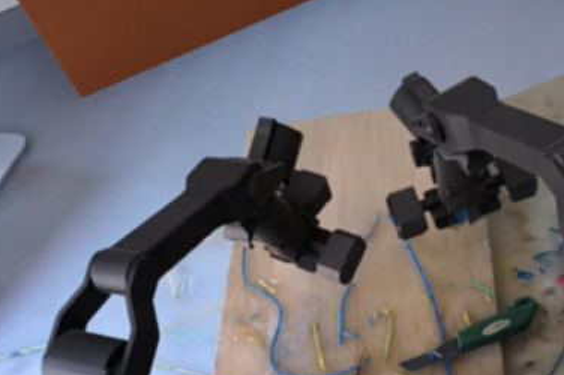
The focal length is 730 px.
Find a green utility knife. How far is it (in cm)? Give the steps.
Location: (497, 330)
Opposite edges: (412, 371), (538, 305)
Apparent span = sqrt((538 - 412)^2 + (371 - 305)^2) = 142 px
Real span: about 18.8 cm
Depth = focal length * real span / apparent span = 730 * 18.8 / 142 = 96.6 cm
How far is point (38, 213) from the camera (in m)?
1.97
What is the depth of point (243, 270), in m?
1.08
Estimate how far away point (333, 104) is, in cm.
201.0
